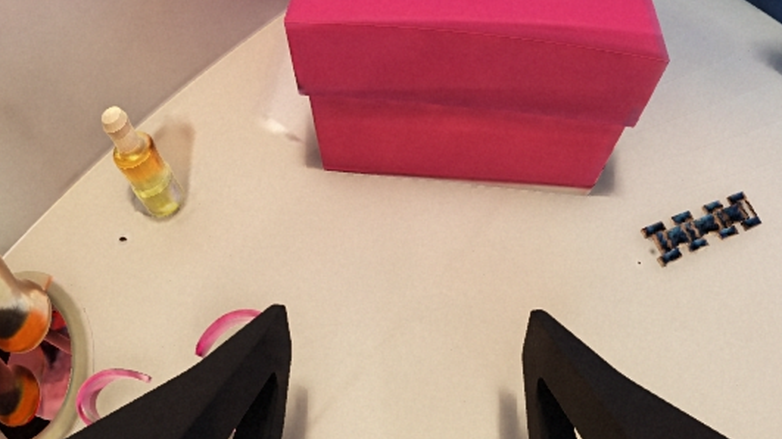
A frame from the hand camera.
[request] Give the sideways, vertical and forward/back distances from the fingertips to the small yellow bottle located at 150,177. Answer in mm. Reply in plain English.
[reply] The small yellow bottle located at 150,177 is 87 millimeters to the left, 6 millimeters up and 64 millimeters forward.
[request] The pink gift box located at 423,155 is the target. How far do I shift sideways and vertically to align? Answer in mm. Reply in plain English.
[reply] Roughly 5 millimeters to the right and 4 millimeters up.
[request] The pink gift box lid located at 461,16 is on the left or the right of the end effector? Reply in plain English.
[reply] Right!
[request] Say how the jaws should travel, in their own frame, to arrive at the surface at 246,28. Answer in mm. Reply in plain English.
[reply] The surface at 246,28 is 74 millimeters to the left, 37 millimeters up and 153 millimeters forward.
[request] Based on the hand-eye camera, up or down to aim at the pink gift box lid located at 461,16? Reply in plain English.
[reply] Up, in its own frame.
[request] Depth to the pink gift box located at 423,155, please. Answer in mm. Reply in plain English.
[reply] The depth is 182 millimeters.
[request] After a 90 millimeters push forward along its pointing axis, is the end effector still shy of the pink gift box lid located at 461,16? Answer yes or no.
[reply] no
